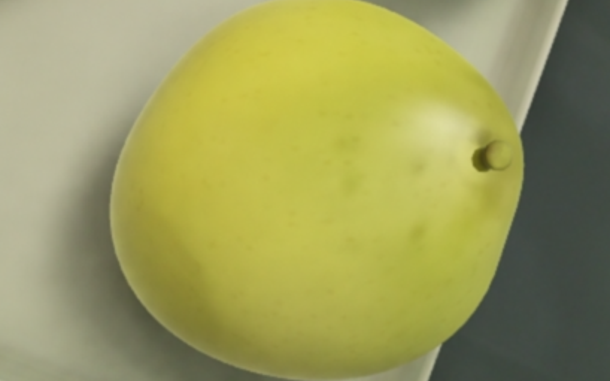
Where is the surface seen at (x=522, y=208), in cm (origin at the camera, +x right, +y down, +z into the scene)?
(5.9, 0.5, 25.8)

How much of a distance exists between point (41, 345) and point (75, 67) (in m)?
0.062

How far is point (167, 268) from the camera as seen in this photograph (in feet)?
0.556

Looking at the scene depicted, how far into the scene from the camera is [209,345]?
178mm

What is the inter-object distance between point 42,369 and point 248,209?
7.8cm

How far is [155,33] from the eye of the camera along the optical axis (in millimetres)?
228

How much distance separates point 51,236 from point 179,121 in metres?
0.064

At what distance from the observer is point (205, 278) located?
0.165 m

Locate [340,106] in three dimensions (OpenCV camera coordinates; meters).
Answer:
(0.006, -0.013, 0.156)

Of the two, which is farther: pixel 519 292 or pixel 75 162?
pixel 519 292

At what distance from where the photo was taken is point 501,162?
6.02 inches

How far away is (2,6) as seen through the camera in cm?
21.8

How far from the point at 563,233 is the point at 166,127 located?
13.4cm

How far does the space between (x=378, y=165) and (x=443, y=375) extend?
0.106 m

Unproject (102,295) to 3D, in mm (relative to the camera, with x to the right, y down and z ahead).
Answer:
(-45, 23, 217)

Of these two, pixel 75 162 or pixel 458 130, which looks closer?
pixel 458 130

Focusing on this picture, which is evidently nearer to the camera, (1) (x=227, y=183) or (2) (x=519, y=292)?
(1) (x=227, y=183)

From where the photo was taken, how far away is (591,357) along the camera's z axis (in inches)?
10.22

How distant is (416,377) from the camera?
0.741 feet

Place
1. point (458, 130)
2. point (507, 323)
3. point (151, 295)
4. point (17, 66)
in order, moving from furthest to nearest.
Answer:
point (507, 323) → point (17, 66) → point (151, 295) → point (458, 130)

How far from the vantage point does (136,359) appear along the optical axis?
0.218 meters

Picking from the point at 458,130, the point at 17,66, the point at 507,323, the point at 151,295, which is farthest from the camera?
the point at 507,323
